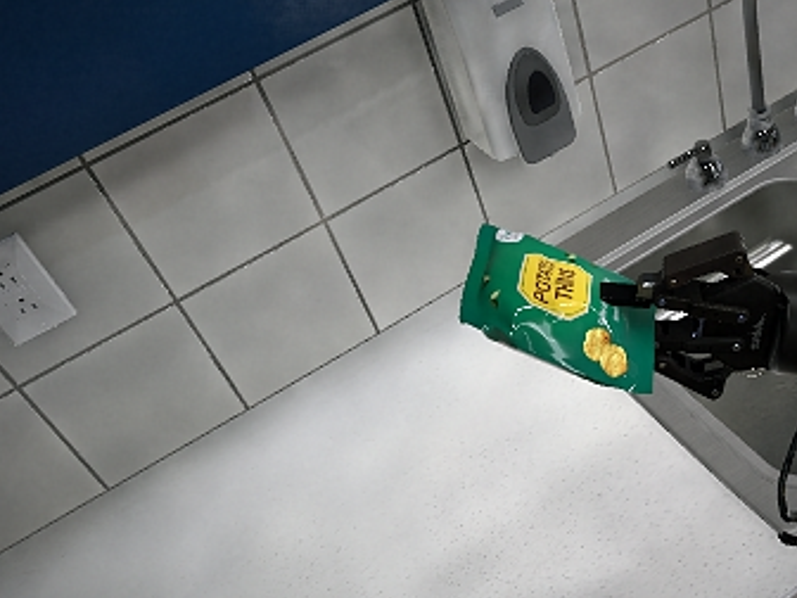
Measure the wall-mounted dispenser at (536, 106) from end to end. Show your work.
Actual size ≈ 14.0 cm
Edges: (522, 47), (549, 156)
Size in the image = √((549 − 522)² + (156 − 47)²) = 112 px
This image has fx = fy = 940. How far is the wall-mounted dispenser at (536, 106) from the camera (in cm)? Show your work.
Distance = focal length × actual size ÷ size in the image = 940 × 14.0 ÷ 112 = 117.5 cm
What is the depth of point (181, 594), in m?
1.06
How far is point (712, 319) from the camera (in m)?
0.67
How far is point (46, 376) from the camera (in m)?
1.09
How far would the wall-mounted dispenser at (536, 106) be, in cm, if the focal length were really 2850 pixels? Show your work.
Distance = focal length × actual size ÷ size in the image = 2850 × 14.0 ÷ 112 = 356.2 cm
